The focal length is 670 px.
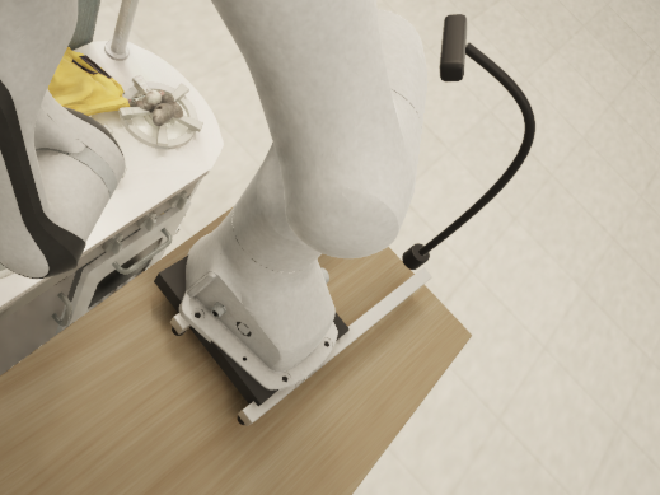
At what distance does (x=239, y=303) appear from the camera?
76.3cm

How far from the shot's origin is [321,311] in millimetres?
804

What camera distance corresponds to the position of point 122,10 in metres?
1.04

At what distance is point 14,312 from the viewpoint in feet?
3.13

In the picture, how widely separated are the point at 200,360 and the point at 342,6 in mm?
519

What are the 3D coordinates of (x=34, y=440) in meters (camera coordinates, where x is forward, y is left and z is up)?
(0.715, 0.322, -0.211)

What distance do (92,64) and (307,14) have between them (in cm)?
74.2

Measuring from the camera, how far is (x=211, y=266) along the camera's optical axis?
0.76m

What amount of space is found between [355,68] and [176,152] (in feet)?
2.17

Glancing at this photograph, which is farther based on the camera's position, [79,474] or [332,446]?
[332,446]

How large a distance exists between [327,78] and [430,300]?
2.072 ft

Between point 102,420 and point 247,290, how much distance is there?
225 mm

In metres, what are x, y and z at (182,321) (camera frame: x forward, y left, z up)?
(0.807, 0.180, -0.090)

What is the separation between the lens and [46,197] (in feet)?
2.04

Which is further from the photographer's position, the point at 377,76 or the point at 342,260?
the point at 342,260

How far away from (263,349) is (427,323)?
0.34 meters

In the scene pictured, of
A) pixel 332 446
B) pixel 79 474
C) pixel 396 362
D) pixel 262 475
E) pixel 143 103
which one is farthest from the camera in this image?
pixel 143 103

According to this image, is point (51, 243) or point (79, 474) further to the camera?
point (79, 474)

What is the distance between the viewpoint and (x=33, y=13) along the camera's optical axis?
506mm

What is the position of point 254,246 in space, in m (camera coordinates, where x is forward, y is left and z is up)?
(0.702, 0.079, 0.001)

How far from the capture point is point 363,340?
0.97m

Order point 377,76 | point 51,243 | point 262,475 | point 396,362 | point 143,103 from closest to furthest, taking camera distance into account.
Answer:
1. point 377,76
2. point 51,243
3. point 262,475
4. point 396,362
5. point 143,103

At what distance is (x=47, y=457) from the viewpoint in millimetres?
714
